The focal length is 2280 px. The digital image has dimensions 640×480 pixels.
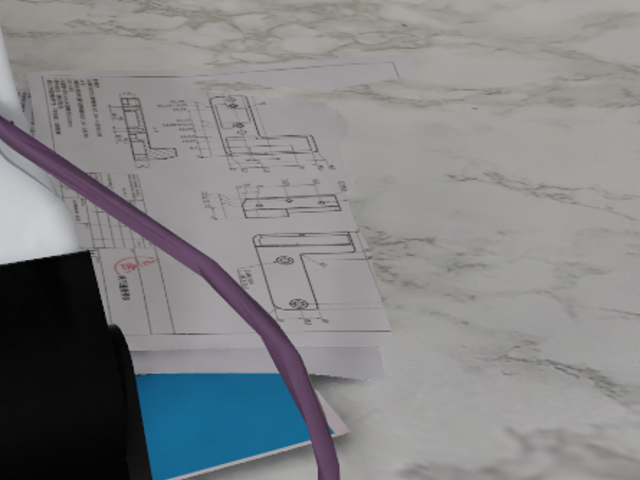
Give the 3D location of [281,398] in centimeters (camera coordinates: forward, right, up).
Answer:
(94.5, -1.6, -6.5)

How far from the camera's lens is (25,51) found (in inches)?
49.70

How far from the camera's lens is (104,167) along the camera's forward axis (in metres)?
1.133

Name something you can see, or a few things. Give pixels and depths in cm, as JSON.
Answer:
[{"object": "white printed paper", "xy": [168, 360], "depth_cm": 97.0}]

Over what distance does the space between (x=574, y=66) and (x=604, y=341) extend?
0.293m

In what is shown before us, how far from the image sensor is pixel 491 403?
37.61 inches

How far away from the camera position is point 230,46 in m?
1.273

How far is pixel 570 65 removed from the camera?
4.129 feet

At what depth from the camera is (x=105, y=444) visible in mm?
706

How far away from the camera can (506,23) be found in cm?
130.8

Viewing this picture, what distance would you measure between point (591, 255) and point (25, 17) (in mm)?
400

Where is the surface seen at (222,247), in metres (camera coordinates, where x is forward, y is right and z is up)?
(1.061, -0.045, -0.004)

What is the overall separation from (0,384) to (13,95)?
101mm

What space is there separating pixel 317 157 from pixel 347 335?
176 millimetres

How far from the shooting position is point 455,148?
116.5cm
